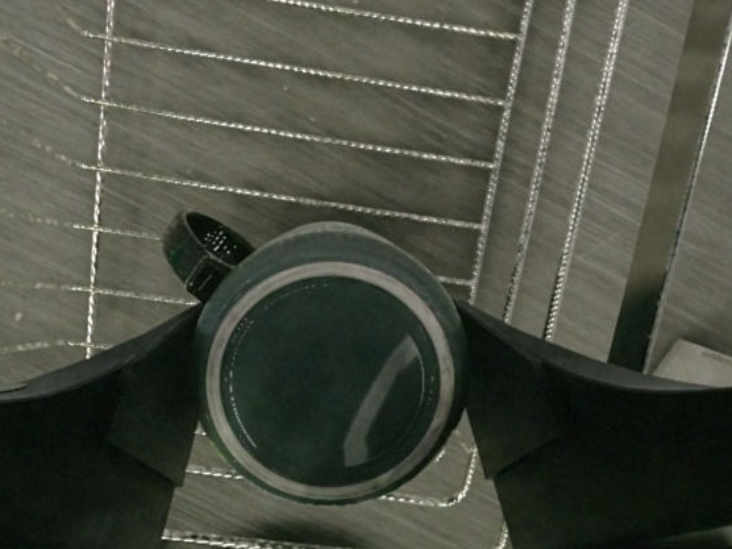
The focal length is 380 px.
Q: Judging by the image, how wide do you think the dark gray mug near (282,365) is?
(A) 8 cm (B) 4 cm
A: A
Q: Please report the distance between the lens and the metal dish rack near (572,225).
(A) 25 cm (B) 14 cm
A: B
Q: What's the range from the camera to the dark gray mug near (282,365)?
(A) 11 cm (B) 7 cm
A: A
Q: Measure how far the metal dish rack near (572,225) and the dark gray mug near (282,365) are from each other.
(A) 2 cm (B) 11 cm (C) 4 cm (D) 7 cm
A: B
